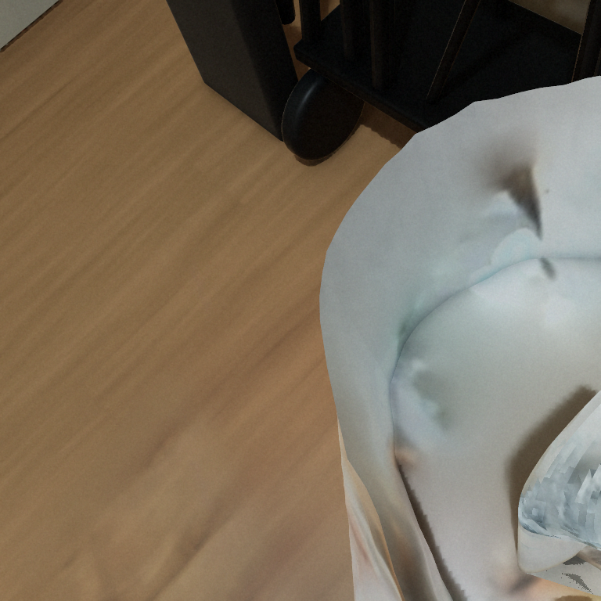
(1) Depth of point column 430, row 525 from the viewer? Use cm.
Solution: 50.2 cm
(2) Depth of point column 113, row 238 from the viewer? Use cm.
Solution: 104.2 cm
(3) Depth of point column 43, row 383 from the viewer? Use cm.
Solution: 96.0 cm
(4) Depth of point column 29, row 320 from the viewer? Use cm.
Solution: 101.0 cm
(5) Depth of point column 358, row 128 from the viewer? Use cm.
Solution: 103.4 cm
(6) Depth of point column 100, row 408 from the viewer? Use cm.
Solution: 92.5 cm
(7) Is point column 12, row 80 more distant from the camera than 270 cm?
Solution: No
